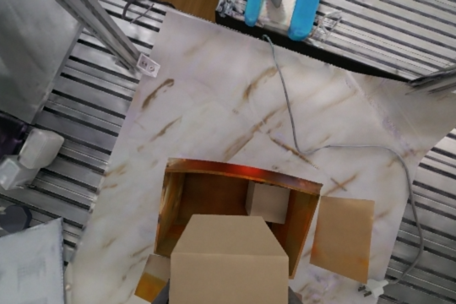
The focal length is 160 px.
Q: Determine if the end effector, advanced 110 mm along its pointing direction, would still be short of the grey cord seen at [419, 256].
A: yep
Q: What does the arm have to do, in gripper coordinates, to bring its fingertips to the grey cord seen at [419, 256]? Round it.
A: right by 38 cm / down by 10 cm / forward by 21 cm
